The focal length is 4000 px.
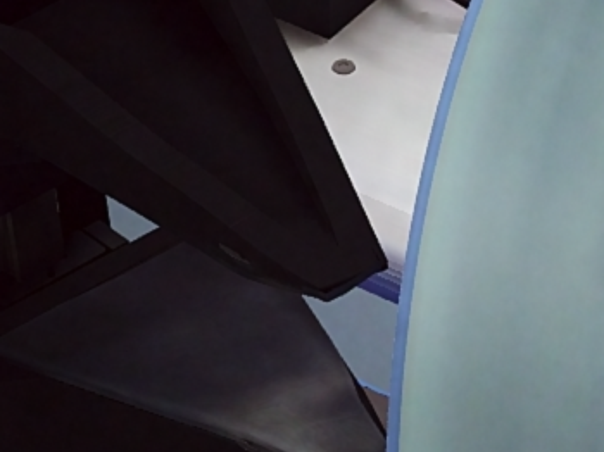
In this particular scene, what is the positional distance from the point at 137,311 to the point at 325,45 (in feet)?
1.201

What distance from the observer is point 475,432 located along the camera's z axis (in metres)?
0.411

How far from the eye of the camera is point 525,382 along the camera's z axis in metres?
0.409

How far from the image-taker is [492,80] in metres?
0.416

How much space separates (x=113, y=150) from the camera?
53.7cm

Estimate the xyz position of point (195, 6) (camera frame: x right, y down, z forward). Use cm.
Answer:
(-1.5, -3.1, 56.7)

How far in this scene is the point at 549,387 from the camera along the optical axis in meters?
0.408

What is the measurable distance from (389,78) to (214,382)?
377 mm

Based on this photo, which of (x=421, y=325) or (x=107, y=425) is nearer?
(x=421, y=325)

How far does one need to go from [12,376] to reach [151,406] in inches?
1.00

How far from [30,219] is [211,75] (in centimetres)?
5.2

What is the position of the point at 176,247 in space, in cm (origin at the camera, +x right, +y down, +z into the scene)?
(-1.9, 0.3, 60.0)

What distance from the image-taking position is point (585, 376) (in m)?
0.407

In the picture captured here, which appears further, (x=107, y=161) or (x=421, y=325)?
(x=107, y=161)

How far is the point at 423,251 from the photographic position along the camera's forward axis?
41.3 centimetres

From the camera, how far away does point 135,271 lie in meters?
0.596

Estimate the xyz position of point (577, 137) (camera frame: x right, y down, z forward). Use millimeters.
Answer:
(28, -9, 412)

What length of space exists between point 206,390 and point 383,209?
339 millimetres

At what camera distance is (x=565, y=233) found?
409 mm
